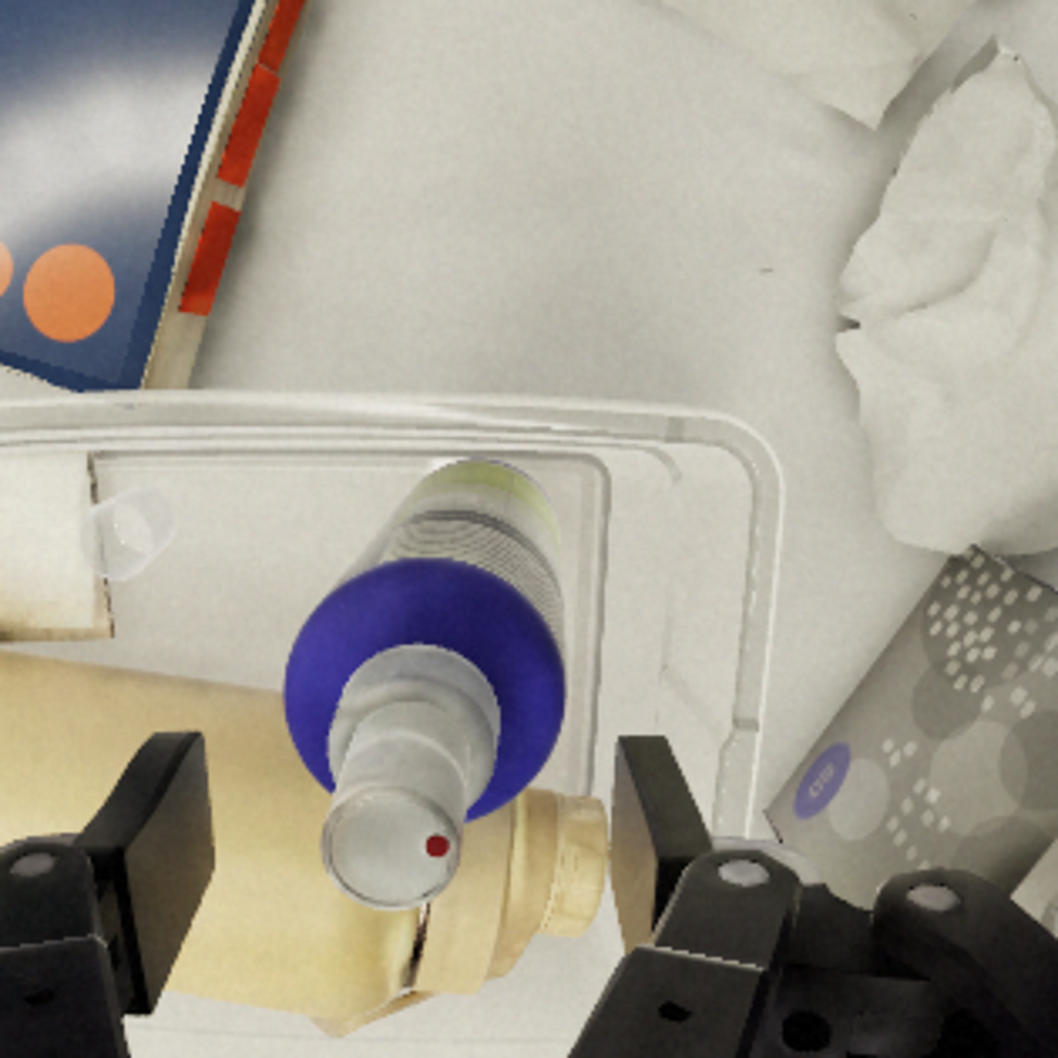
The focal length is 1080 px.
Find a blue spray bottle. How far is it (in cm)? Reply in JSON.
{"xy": [498, 545], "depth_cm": 21.1}
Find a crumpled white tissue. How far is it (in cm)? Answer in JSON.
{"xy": [985, 381], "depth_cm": 26.9}
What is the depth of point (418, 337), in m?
0.304
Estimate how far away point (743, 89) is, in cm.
27.8
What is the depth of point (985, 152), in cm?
24.2
